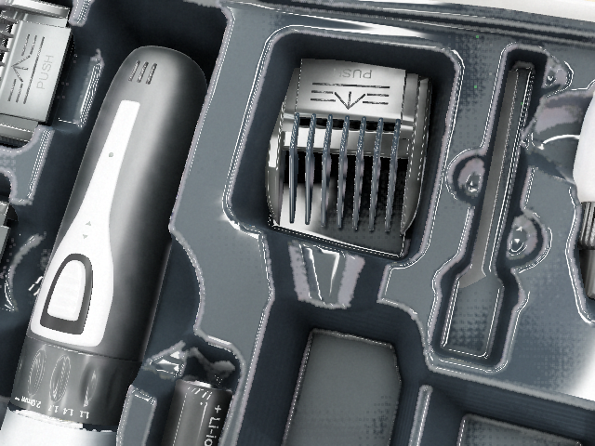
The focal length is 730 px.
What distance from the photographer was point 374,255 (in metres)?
0.219

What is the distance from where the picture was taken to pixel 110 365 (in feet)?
0.715

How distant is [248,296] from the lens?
0.662 ft

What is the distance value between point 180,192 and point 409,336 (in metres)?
0.077

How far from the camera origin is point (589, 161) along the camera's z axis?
7.61 inches

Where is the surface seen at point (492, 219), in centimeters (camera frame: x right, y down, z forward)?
(5.4, -0.1, 20.2)

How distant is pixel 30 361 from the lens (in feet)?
0.710

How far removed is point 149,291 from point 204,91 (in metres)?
0.070

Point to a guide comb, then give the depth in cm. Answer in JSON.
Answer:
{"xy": [337, 81], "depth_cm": 22.3}

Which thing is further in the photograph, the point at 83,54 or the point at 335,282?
the point at 83,54

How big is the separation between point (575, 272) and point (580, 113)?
1.79 inches

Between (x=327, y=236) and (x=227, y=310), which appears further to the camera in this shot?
(x=327, y=236)

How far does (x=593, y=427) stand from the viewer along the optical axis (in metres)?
0.195

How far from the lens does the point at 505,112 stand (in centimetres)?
20.7

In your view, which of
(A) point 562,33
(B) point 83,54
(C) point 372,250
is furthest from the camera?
(B) point 83,54

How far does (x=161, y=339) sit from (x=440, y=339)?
0.084m

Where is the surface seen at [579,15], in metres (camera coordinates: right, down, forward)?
(0.078, -0.057, 0.202)

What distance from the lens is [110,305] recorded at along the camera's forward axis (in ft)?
0.713
